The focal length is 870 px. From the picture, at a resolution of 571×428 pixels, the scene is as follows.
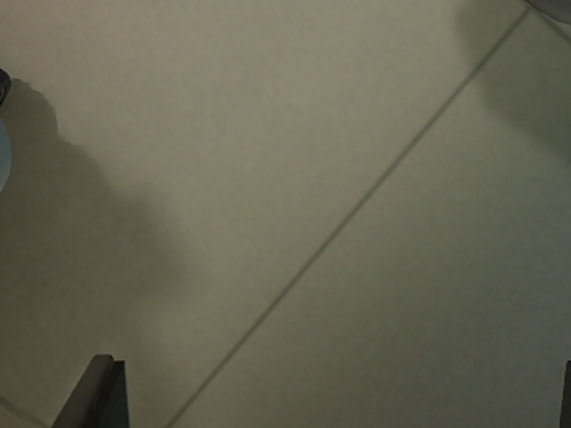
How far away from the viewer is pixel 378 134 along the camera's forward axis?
1.073 m

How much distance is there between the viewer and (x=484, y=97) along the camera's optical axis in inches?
41.44

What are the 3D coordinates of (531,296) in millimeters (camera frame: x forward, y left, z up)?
(1140, -327, -110)

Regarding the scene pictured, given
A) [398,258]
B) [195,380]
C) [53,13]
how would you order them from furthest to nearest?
[195,380]
[398,258]
[53,13]

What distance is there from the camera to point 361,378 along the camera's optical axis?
1.192 metres

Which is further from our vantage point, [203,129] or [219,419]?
[219,419]

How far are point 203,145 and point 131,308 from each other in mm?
249

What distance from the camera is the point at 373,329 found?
116.5cm

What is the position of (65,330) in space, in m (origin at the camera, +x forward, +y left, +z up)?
(1.183, 0.297, -0.158)

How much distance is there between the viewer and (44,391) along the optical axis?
3.990 ft

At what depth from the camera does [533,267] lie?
3.695 ft

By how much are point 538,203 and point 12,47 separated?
67.8 cm

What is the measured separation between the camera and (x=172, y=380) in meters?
1.203

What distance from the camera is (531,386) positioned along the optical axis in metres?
1.186

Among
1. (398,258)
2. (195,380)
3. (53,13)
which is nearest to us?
(53,13)

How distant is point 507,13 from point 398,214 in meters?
0.281

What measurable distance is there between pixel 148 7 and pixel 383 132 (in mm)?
320

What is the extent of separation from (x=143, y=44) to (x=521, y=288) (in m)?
0.577

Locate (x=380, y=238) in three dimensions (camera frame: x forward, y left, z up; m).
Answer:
(1.120, -0.123, -0.032)

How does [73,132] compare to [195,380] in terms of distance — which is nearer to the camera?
[73,132]

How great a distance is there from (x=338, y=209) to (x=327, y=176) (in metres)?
0.048

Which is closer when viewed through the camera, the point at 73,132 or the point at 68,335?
the point at 73,132

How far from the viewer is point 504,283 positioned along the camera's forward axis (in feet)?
3.725
